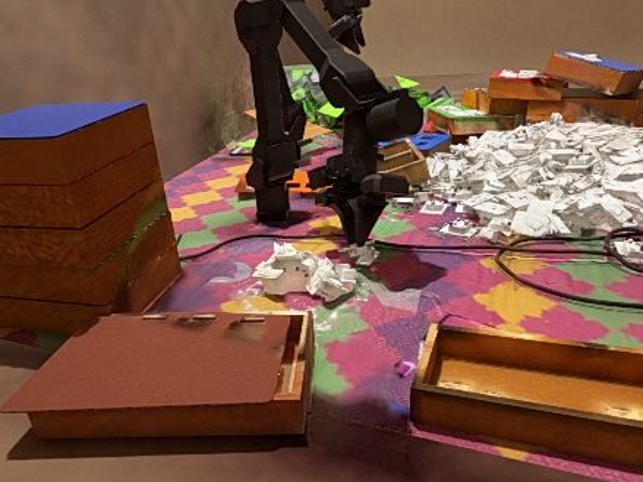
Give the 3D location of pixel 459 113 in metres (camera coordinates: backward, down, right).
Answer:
(-1.494, -0.341, 0.368)

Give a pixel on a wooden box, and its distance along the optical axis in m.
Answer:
(561, 415), 0.489 m

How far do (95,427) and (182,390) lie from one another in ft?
0.335

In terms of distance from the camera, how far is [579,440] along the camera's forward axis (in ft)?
1.619

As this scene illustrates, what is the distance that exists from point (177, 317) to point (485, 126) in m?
1.113

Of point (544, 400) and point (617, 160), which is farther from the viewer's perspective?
point (617, 160)

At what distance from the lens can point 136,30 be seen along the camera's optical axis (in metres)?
1.253

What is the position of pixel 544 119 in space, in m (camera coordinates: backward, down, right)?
(-1.432, -0.308, 0.567)

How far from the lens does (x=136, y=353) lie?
591 millimetres

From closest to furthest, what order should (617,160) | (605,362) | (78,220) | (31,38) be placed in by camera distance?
(605,362)
(78,220)
(31,38)
(617,160)

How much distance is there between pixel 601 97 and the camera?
1.344 m

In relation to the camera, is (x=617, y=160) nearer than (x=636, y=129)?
Yes

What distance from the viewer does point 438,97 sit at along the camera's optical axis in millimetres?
1985

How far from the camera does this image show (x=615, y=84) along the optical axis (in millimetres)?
1261

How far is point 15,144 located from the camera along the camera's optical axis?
0.607 metres

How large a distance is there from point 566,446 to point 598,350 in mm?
127

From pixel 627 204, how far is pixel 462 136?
2.061 ft

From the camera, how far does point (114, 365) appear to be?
1.875 feet
